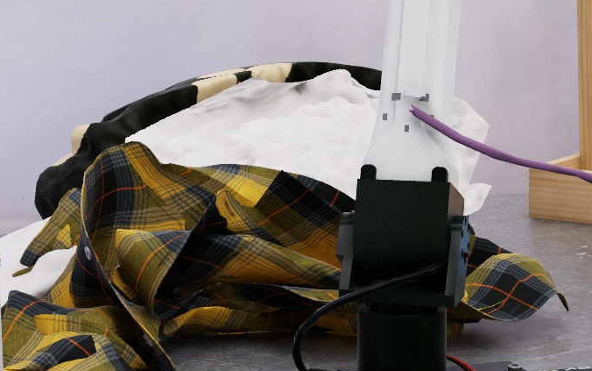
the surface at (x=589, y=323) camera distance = 5.0 ft.
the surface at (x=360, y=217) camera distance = 4.2 ft.
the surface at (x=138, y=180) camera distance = 4.9 ft.
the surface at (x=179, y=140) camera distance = 5.6 ft.
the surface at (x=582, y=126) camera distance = 6.7 ft.
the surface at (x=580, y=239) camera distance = 6.1 ft.
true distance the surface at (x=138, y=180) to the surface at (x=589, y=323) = 1.3 ft.
